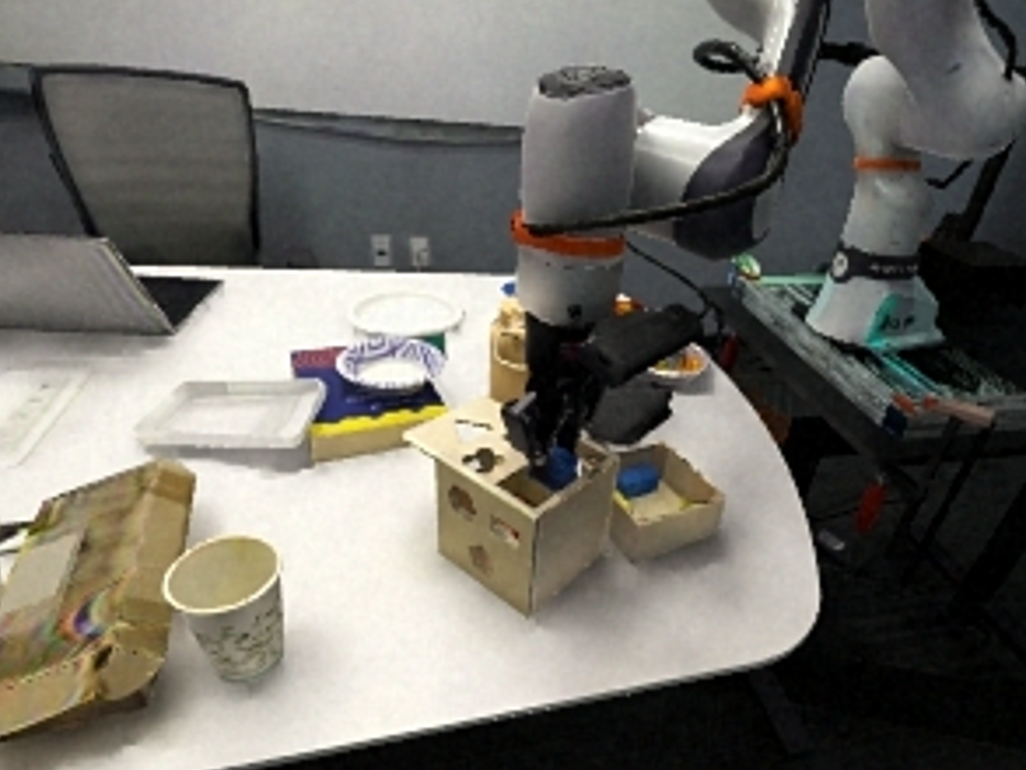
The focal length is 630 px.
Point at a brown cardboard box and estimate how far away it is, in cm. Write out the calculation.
Pixel: (50, 614)
Edges: (37, 734), (155, 458)
Span in pixels = √((155 - 37)² + (734 - 458)²) = 300 px
Real span ≈ 27.2 cm
Distance from the camera = focal length × real span / span in pixels = 630 × 27.2 / 300 = 57.1 cm
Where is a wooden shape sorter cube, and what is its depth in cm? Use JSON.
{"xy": [488, 495], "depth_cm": 61.7}
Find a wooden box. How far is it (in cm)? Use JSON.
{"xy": [684, 526], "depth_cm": 76.0}
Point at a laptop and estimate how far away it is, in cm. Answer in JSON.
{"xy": [82, 278], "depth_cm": 94.0}
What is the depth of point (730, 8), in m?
0.557
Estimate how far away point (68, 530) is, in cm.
62.0
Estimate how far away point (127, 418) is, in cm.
88.0
